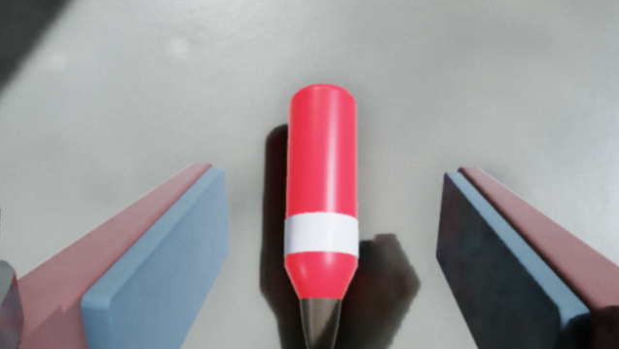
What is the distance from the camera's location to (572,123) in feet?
0.434

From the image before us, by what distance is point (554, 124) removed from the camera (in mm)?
133

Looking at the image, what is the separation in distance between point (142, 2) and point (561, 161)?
0.131 m

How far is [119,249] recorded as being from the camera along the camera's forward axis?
0.063 metres

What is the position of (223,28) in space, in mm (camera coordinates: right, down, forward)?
(-26, -42, 159)

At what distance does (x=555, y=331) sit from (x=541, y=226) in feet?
0.078

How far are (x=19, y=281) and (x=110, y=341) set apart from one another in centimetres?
1.2

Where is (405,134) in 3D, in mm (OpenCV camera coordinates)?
(26, -10, 138)

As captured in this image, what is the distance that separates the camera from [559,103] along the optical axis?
0.135 m

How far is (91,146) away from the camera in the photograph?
0.152 meters

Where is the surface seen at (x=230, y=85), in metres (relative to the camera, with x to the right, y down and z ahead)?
(-0.023, -0.025, 0.152)

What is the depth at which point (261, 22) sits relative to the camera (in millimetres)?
157

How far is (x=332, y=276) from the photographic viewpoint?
113mm

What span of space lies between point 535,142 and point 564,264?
8.1cm

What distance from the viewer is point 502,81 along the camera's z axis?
139mm

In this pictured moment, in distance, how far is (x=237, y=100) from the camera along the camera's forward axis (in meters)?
0.150
